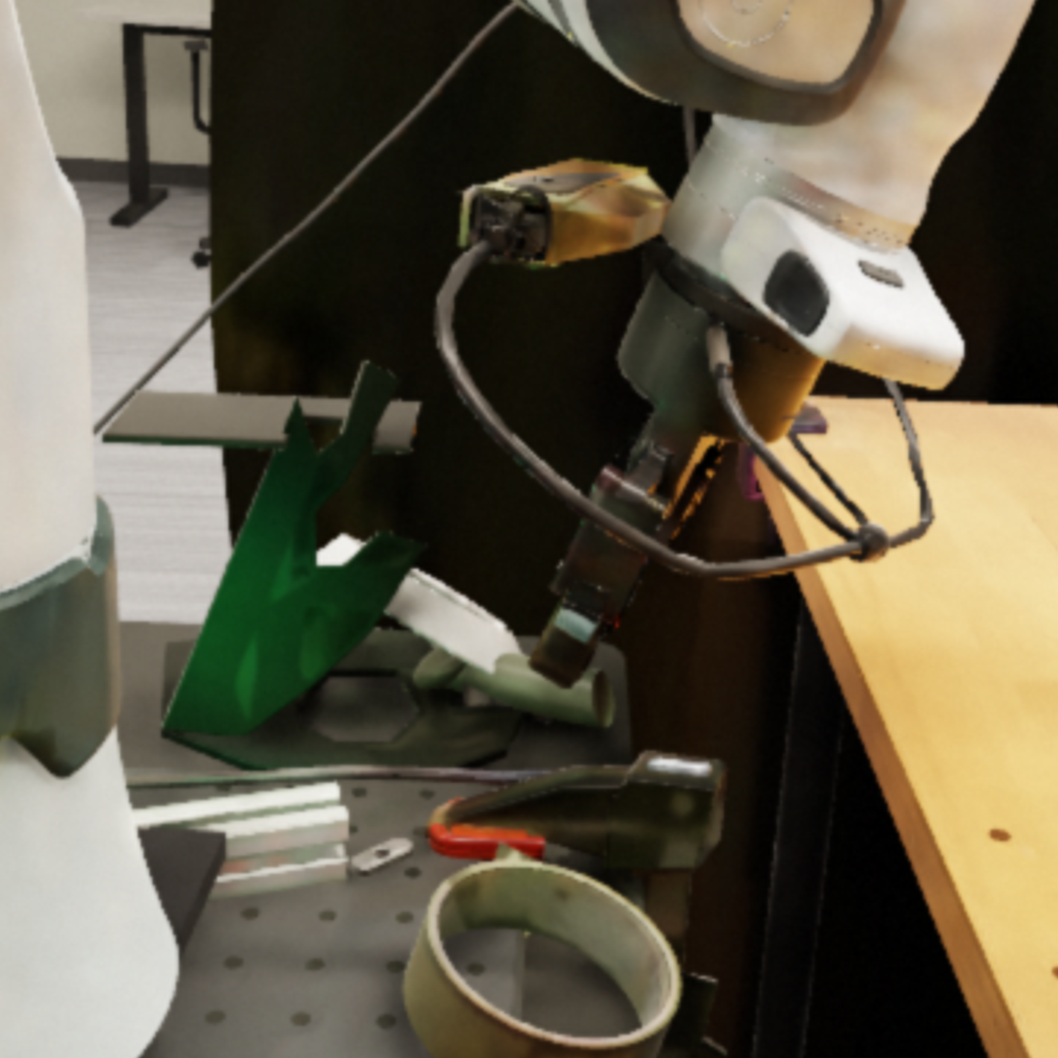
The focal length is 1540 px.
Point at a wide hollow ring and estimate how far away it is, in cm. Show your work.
Pixel: (490, 1056)
Opposite edges: (416, 938), (663, 1037)
Apparent size = sqrt((663 - 416)^2 + (1037 - 938)^2) = 266 px
Actual size ≈ 7.9 cm
Distance = focal length * actual size / apparent size = 1540 * 7.9 / 266 = 45.7 cm
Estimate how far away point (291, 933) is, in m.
0.503
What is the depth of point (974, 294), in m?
1.145
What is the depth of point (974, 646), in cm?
73.8
